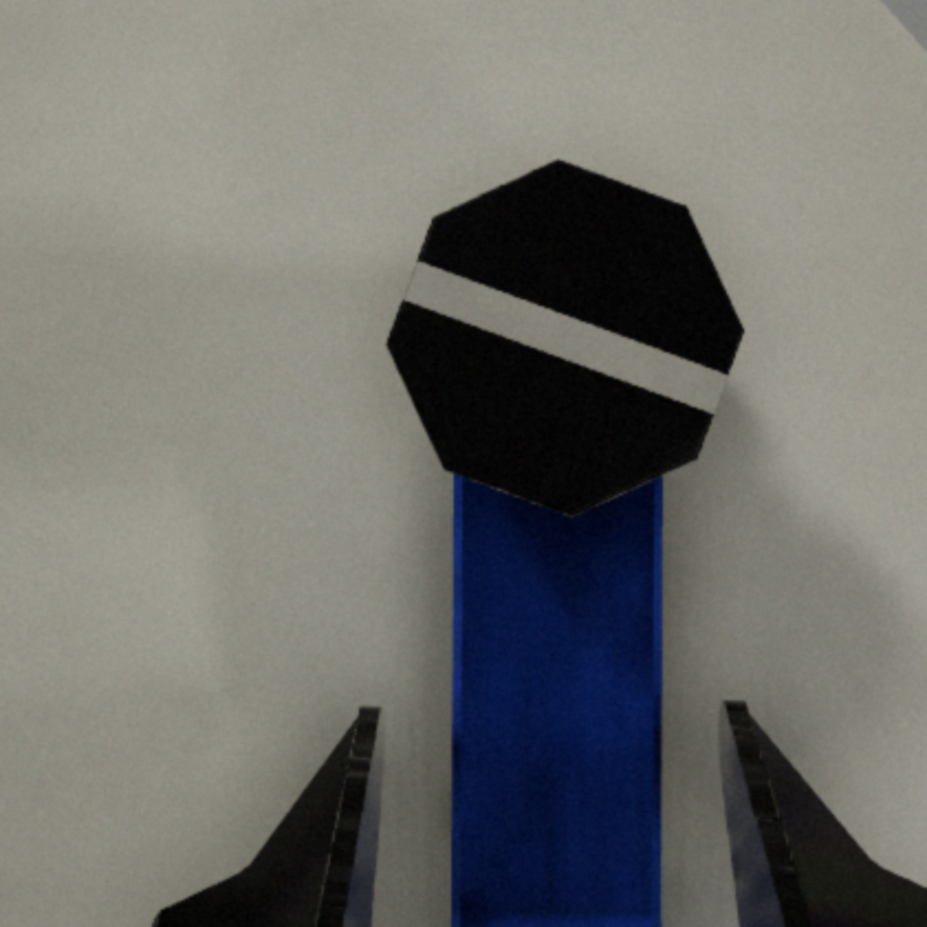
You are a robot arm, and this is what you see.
> The gripper tips — how far from the spot at x=131, y=672 in inches?
1.7
> what move, relative to the hand itself, reaches the spot at x=146, y=813
I need it in inches.
left 1.5, down 0.6 and forward 0.2
